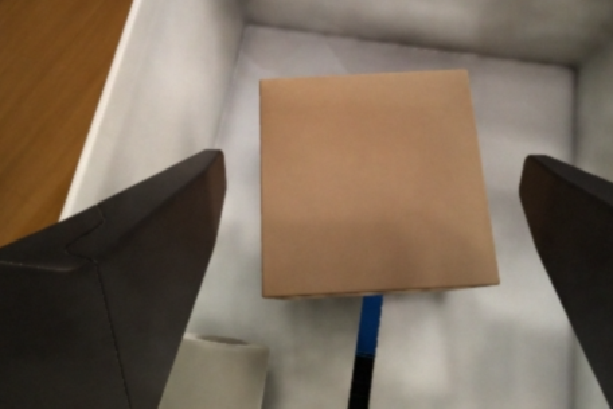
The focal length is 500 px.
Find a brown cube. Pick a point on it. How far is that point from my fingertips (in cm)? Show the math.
Where the fingertips would meet: pixel (373, 174), depth ≈ 11.2 cm
Brown cube: pixel (352, 156), depth ≈ 13.2 cm
Ahead = object depth - fingertip depth = 13.2 - 11.2 = 2.0 cm
Right of the fingertips ≈ -0.4 cm
Down from the fingertips ≈ -0.3 cm
Distance = √(ahead² + right² + down²) = √(2.0² + (-0.4)² + (-0.3)²) = 2.1 cm
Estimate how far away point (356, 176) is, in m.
0.131
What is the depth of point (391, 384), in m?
0.166
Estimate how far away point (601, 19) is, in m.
0.170
